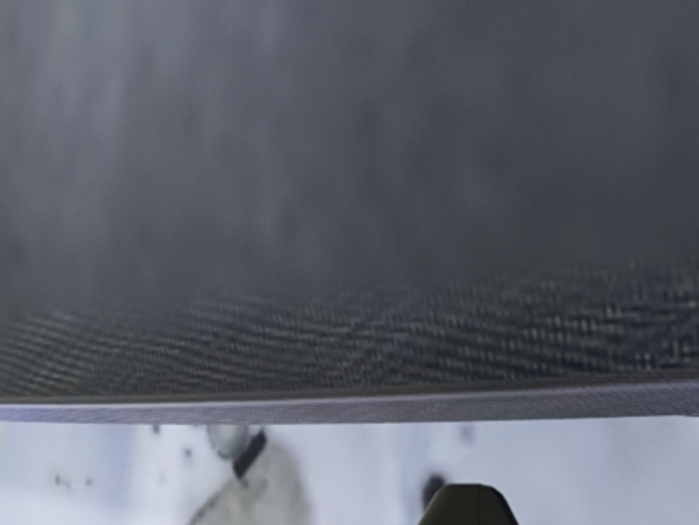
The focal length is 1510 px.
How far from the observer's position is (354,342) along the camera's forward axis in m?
0.12

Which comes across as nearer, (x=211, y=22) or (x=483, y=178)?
(x=483, y=178)

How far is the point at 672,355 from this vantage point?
0.09 metres

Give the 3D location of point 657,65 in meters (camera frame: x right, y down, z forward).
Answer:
(0.018, -0.012, 0.089)

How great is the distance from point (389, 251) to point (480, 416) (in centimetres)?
1.6

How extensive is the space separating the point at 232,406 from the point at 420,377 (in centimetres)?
2.8

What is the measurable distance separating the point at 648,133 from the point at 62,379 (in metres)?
0.08

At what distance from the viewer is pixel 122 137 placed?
0.441 feet

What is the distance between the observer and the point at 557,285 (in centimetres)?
9.8

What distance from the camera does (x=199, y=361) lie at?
13.2 cm

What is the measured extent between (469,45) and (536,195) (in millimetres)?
11

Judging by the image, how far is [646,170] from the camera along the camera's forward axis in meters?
0.09

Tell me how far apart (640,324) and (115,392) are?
0.07m

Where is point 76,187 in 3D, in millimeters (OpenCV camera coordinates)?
(-25, -7, 141)

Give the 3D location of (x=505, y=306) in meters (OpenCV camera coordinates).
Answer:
(0.011, 0.003, 0.102)

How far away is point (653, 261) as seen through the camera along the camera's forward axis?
0.300 feet

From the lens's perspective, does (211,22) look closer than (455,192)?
No

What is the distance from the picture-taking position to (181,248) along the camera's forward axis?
129 millimetres

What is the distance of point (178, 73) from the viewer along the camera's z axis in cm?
12.8
